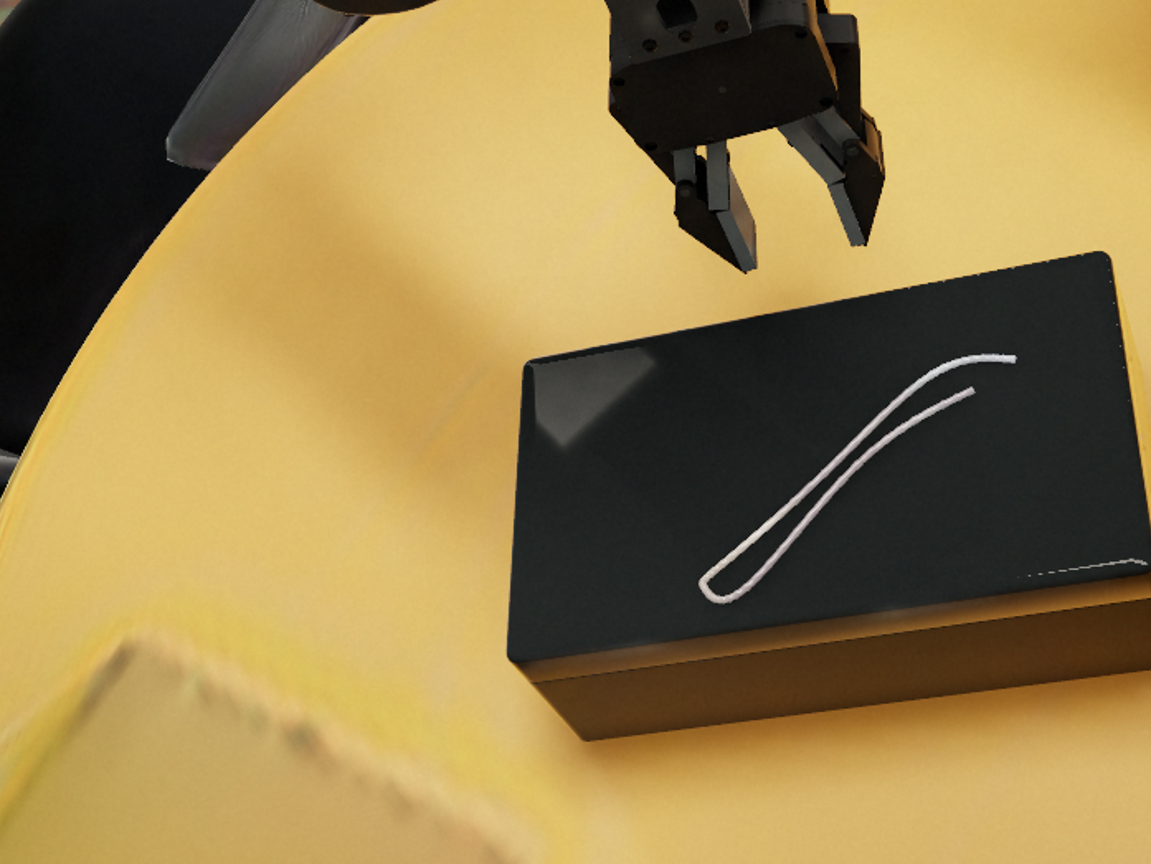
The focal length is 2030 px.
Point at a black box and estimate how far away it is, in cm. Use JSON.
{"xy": [1013, 512], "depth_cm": 73.2}
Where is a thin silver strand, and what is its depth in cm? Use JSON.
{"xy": [986, 357], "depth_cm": 77.1}
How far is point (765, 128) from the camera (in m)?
0.758
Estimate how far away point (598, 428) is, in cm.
82.0
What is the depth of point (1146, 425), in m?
0.797
